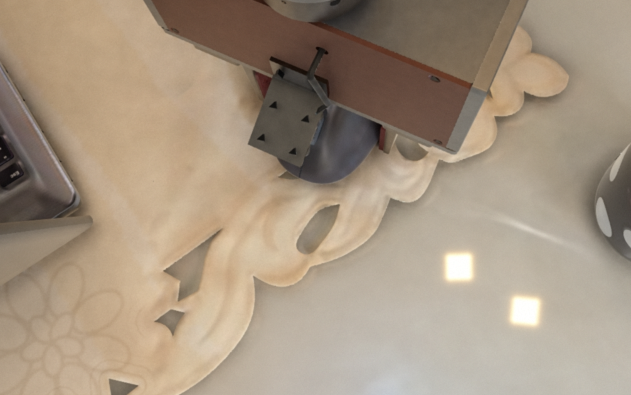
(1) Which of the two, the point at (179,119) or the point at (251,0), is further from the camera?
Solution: The point at (179,119).
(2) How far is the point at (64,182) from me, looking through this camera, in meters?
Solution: 0.421 m.
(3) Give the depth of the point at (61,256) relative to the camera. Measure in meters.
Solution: 0.432 m.
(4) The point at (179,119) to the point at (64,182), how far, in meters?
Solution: 0.075 m.
